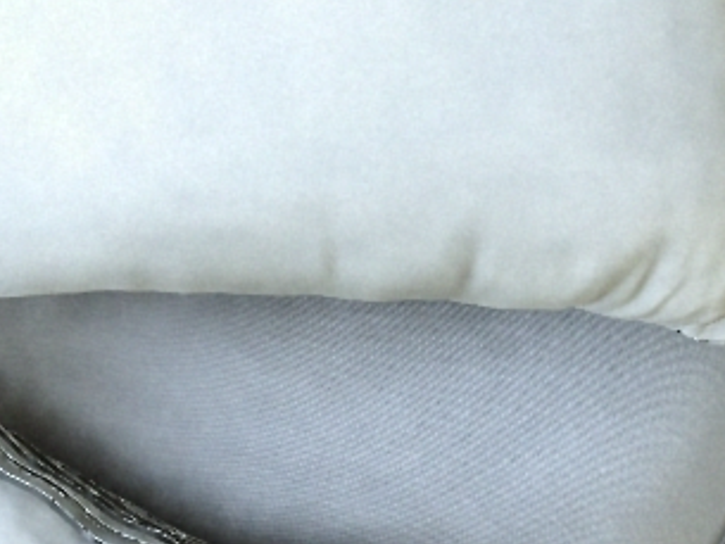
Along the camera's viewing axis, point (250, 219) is 232 millimetres out.
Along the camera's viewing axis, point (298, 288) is 262 millimetres out.
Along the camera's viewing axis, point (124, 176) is 234 millimetres out.
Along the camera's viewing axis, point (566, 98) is 209 millimetres out.
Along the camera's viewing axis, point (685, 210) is 218 millimetres out.
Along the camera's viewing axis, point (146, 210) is 237 millimetres out.
